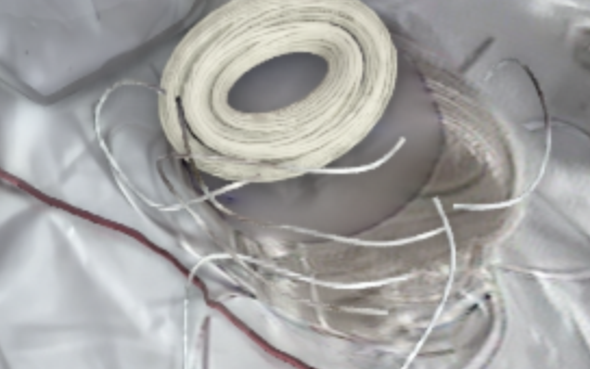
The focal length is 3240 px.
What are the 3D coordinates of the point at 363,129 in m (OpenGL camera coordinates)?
(0.055, 0.045, -2.629)

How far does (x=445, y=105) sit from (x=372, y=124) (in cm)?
6.9

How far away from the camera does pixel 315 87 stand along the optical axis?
267.6 centimetres

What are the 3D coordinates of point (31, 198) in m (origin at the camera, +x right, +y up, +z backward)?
(-0.215, -0.012, -2.645)

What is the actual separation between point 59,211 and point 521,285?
0.379m

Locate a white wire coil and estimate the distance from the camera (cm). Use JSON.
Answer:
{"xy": [289, 142], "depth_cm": 260.4}

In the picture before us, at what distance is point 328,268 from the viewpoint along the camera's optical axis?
102.95 inches

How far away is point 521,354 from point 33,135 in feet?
1.440

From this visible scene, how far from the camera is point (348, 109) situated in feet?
8.592

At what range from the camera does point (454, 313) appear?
2597 millimetres

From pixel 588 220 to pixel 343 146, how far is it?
0.207m

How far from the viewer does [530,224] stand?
262.5 centimetres

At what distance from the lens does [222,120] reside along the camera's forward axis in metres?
2.619

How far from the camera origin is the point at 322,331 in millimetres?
2594

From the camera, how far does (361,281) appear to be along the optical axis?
261.0 cm
